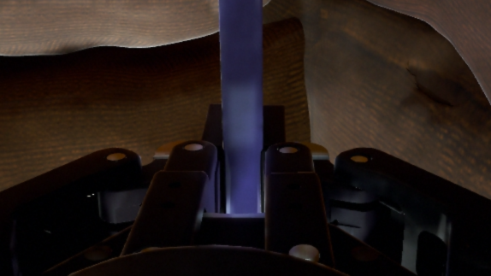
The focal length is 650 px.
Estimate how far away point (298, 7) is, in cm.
44.0
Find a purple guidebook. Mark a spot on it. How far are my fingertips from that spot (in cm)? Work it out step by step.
Where the fingertips would meet: pixel (246, 133), depth ≈ 21.2 cm
Purple guidebook: pixel (237, 55), depth ≈ 16.4 cm
Ahead = object depth - fingertip depth = 16.4 - 21.2 = -4.8 cm
Right of the fingertips ≈ -0.1 cm
Down from the fingertips ≈ -2.2 cm
Straight-line distance = √(ahead² + right² + down²) = √((-4.8)² + (-0.1)² + (-2.2)²) = 5.3 cm
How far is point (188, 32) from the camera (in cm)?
37.8
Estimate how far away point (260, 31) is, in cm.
16.2
